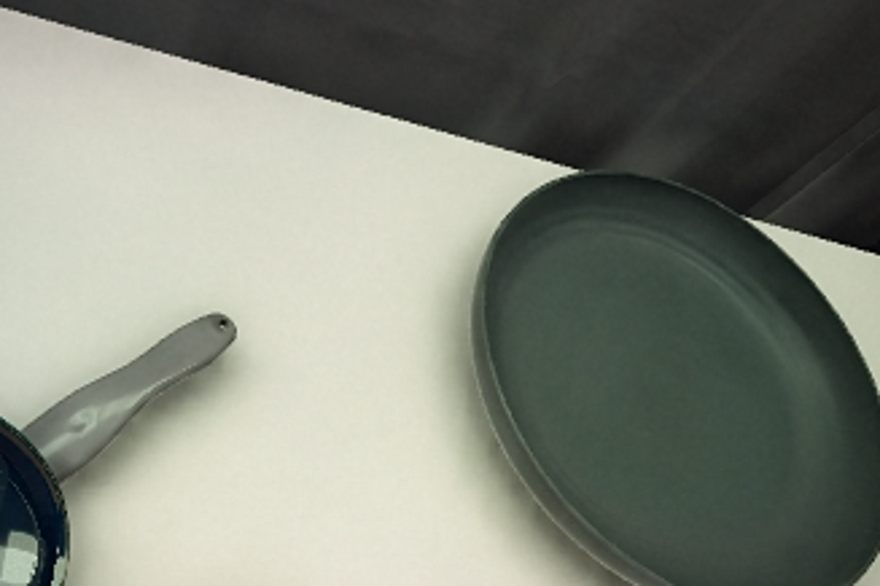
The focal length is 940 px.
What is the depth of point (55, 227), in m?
0.42
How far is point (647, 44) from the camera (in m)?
1.15
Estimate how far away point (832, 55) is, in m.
1.17
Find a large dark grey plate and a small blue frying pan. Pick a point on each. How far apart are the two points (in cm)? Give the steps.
Large dark grey plate: pixel (622, 297), depth ≈ 53.1 cm
Small blue frying pan: pixel (108, 407), depth ≈ 36.0 cm
Difference across the image ≈ 24.3 cm
Depth difference = 53.1 − 36.0 = 17.1 cm
Distance = √(difference across the image² + depth difference²) = √(24.3² + 17.1²) = 29.7 cm
